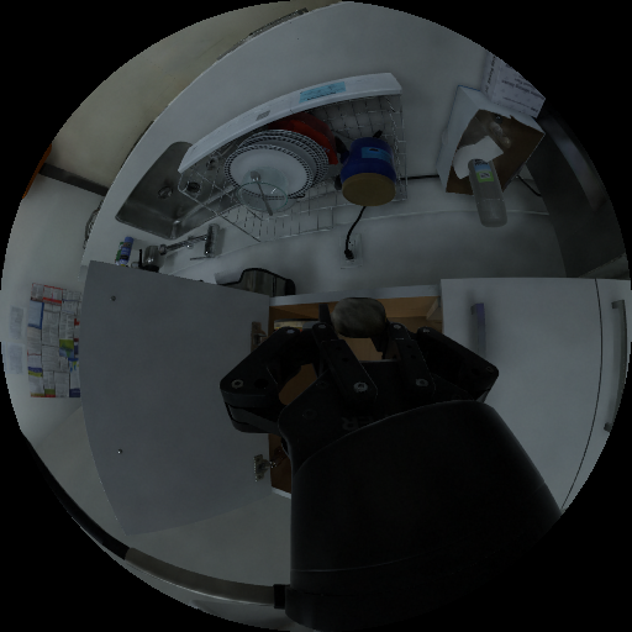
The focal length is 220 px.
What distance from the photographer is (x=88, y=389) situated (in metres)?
0.166

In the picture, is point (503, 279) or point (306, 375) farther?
point (306, 375)

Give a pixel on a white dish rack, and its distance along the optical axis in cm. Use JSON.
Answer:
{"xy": [228, 135], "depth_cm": 33.7}

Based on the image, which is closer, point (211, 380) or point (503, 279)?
point (503, 279)

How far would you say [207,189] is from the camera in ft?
2.772

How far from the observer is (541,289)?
209 millimetres

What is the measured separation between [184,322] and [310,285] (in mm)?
509

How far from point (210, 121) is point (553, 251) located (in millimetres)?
1117

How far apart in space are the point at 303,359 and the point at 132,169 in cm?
91.1

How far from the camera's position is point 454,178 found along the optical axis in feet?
1.653

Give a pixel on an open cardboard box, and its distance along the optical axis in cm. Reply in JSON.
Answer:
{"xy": [449, 166], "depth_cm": 40.1}

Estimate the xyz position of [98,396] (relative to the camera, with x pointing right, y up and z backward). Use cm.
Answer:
(-29.9, -11.1, -17.7)

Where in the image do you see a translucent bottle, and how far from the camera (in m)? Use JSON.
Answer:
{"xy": [480, 185], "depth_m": 0.387}

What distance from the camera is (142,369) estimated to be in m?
0.238

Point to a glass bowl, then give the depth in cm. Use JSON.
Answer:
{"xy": [247, 191], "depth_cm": 57.5}

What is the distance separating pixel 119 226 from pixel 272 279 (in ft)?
3.354

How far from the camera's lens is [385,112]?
1.201ft

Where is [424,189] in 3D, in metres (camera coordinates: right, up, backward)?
(0.370, 0.434, -0.597)

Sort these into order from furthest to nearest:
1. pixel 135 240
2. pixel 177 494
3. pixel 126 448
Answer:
pixel 135 240, pixel 177 494, pixel 126 448

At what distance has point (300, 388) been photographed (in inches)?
21.52

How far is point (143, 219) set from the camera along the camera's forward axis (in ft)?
2.864
